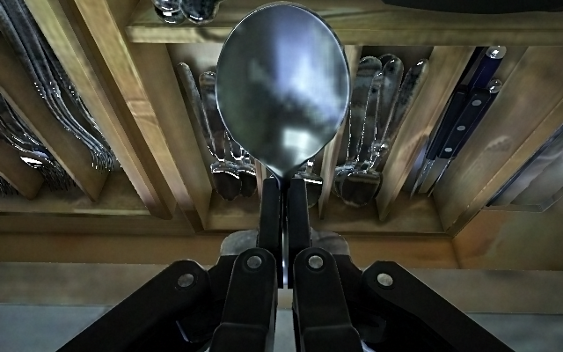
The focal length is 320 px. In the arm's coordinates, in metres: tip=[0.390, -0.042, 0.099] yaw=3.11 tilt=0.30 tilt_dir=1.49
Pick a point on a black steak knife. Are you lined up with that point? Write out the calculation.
Black steak knife: pixel (475, 108)
Spot straight below the gripper: (285, 17)
Error right in the image: about 0.153 m
Error up in the image: about -0.064 m
Image right, in the arm's axes = (cos(yaw), sin(yaw)) = (cos(3.11), sin(3.11)) = (-1.000, 0.032)
Image up, in the arm's axes = (-sin(yaw), cos(yaw)) = (-0.032, -1.000)
Move = error right * image right + error up * image up = 0.153 * (-1.000, 0.032) + (-0.064) * (-0.032, -1.000) = (-0.151, 0.069) m
New position = tip + move = (0.390, -0.042) + (-0.151, 0.069) = (0.239, 0.027) m
Length of the move = sqrt((-0.151)^2 + 0.069^2) = 0.166 m
Lined up (within 0.02 m)? 0.166 >= 0.02, so no
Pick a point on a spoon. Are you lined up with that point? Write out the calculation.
Spoon: pixel (358, 191)
Spot straight below the gripper: (285, 17)
Error right in the image: about 0.082 m
Error up in the image: about -0.188 m
Image right, in the arm's axes = (cos(yaw), sin(yaw)) = (cos(3.11), sin(3.11)) = (-1.000, 0.032)
Image up, in the arm's axes = (-sin(yaw), cos(yaw)) = (-0.032, -1.000)
Move = error right * image right + error up * image up = 0.082 * (-1.000, 0.032) + (-0.188) * (-0.032, -1.000) = (-0.076, 0.191) m
New position = tip + move = (0.390, -0.042) + (-0.076, 0.191) = (0.314, 0.149) m
Length of the move = sqrt((-0.076)^2 + 0.191^2) = 0.206 m
Lined up (within 0.02 m)? 0.206 >= 0.02, so no
